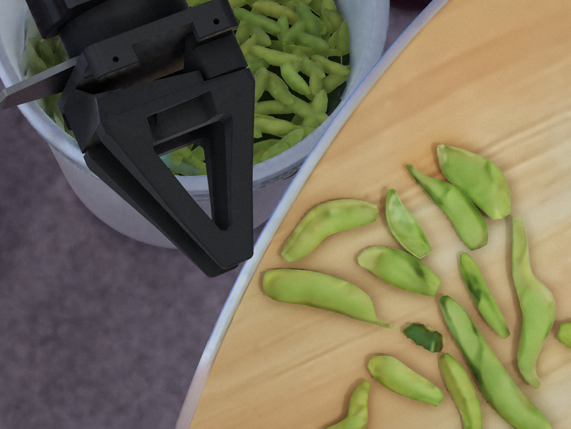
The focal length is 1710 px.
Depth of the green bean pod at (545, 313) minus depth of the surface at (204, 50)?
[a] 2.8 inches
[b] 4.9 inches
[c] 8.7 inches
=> [b] 4.9 inches
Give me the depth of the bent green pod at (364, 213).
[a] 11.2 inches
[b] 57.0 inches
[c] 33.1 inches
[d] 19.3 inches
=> [c] 33.1 inches
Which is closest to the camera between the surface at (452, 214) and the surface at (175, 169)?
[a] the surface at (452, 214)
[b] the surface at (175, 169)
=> [a] the surface at (452, 214)
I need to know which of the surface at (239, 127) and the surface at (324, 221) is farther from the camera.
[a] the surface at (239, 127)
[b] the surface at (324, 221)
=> [b] the surface at (324, 221)
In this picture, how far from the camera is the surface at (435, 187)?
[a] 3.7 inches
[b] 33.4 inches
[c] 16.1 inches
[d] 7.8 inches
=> [b] 33.4 inches
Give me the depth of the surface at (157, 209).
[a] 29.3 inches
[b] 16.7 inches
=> [a] 29.3 inches
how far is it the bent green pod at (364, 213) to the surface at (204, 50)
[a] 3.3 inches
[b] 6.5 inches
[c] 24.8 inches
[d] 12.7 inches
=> [b] 6.5 inches
